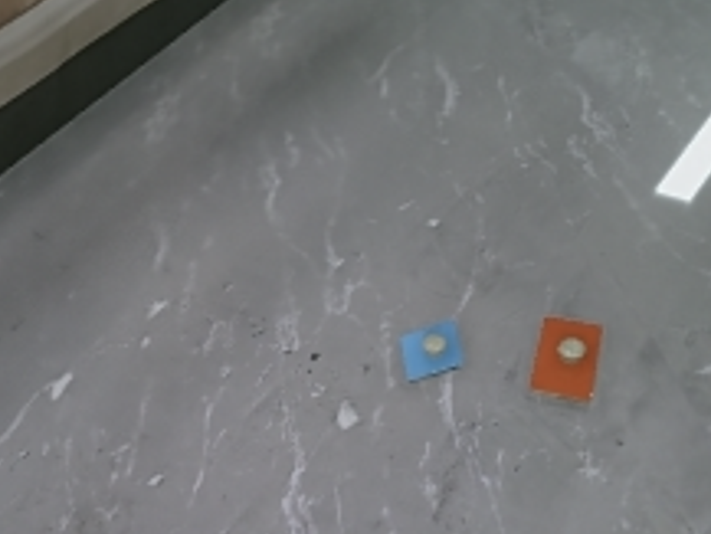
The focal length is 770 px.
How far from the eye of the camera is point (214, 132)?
0.65 meters

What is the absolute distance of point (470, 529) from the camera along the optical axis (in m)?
0.39

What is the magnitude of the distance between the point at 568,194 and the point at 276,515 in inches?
11.59

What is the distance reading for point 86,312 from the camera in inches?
19.90

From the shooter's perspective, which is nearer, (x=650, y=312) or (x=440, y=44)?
(x=650, y=312)

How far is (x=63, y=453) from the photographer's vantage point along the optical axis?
424 millimetres

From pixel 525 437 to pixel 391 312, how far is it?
11.0cm

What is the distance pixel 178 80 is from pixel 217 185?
0.18 metres

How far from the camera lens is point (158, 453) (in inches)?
16.63

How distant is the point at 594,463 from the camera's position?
412 mm

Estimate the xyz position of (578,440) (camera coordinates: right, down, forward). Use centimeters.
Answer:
(10.3, 8.7, 42.1)

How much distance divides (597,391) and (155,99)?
0.46 m

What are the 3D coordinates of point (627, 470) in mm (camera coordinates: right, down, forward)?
(122, 98, 409)

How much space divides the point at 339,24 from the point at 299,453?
474mm

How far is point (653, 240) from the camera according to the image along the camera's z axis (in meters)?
0.52

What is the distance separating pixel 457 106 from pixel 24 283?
1.183ft

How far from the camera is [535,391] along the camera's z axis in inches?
17.35

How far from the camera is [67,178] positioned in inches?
24.42

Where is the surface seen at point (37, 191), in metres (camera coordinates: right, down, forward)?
(-0.271, -0.064, 0.611)
